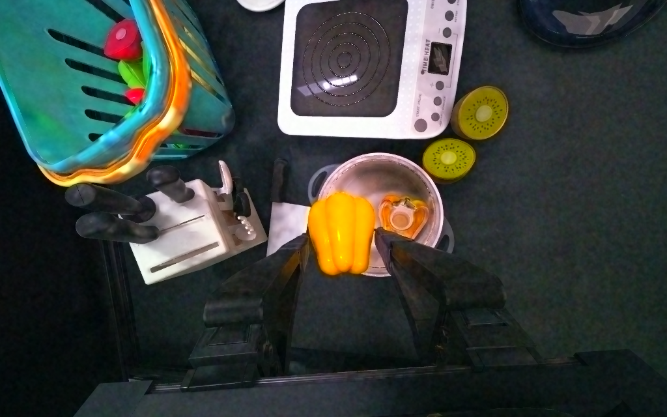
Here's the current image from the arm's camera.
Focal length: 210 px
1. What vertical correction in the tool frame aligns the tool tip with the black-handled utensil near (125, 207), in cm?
up by 2
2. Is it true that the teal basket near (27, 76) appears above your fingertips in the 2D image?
yes
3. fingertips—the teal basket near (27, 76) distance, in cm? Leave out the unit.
35
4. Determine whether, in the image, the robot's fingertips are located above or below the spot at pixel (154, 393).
above
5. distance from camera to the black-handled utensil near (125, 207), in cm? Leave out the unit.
15
